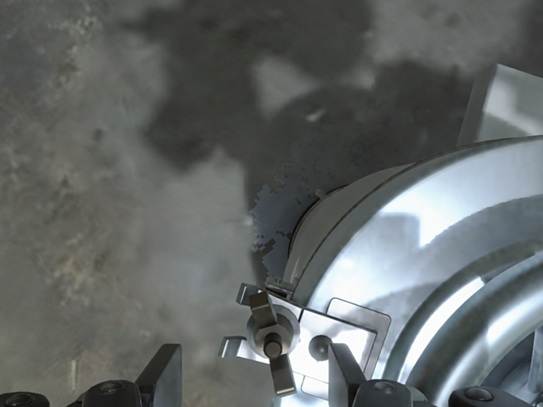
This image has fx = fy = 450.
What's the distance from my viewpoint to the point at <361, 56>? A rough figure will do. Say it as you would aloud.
Twenty-three inches.
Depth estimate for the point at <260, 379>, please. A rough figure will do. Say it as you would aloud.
Twenty-four inches.
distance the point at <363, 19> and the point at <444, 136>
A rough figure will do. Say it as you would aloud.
Seven inches.
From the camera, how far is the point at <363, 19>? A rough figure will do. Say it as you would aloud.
Twenty-three inches.
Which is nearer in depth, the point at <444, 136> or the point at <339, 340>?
The point at <339, 340>.
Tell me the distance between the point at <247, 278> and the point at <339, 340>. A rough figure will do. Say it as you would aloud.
Seventeen inches.
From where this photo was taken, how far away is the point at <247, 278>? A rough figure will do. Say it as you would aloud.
Twenty-three inches.
